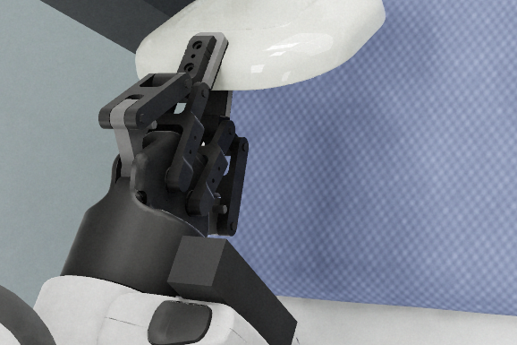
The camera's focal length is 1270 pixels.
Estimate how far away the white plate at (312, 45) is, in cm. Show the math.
Physical size ≈ 15.1 cm
Edges: (138, 46), (382, 24)
Size in pixels = √((382 - 138)² + (46 - 24)²) = 245 px
Depth = focal length · physical size / size in pixels = 1270 · 15.1 / 245 = 78.3 cm
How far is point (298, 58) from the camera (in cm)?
73.0
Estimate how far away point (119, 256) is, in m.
0.65
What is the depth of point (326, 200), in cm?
86.3
